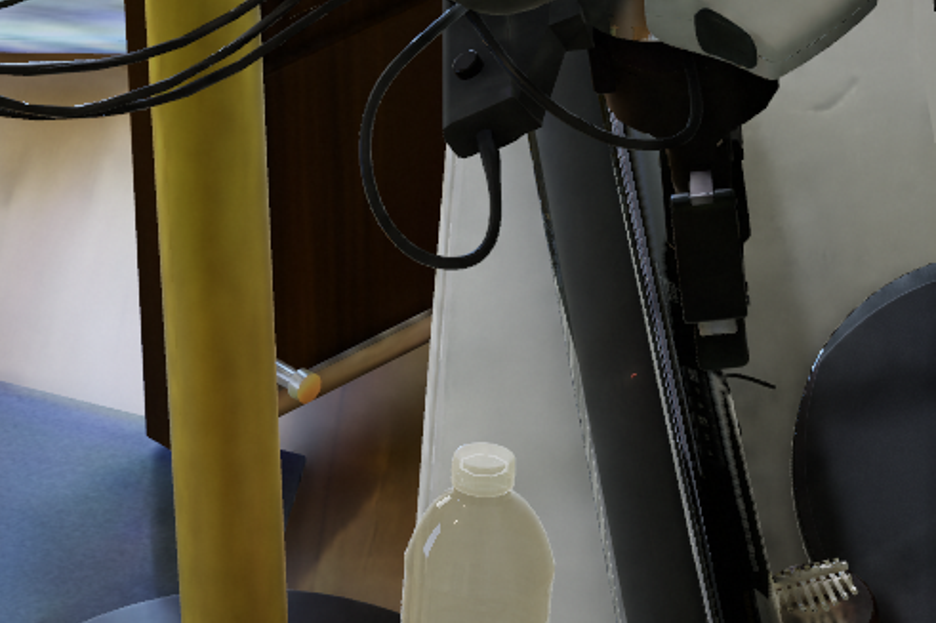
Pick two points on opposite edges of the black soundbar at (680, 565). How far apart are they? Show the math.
Physical size ≈ 7.7 cm
Edge pixels: (608, 578), (766, 550)
Size in pixels = √((766 - 608)² + (578 - 550)²) = 160 px
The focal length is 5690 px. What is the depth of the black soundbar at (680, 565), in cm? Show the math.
Depth = focal length · physical size / size in pixels = 5690 · 7.7 / 160 = 273.8 cm
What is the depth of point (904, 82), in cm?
304.8
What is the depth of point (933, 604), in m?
2.628
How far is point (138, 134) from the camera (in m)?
3.738
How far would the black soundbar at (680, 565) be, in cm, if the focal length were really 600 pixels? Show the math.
Depth = focal length · physical size / size in pixels = 600 · 7.7 / 160 = 28.9 cm
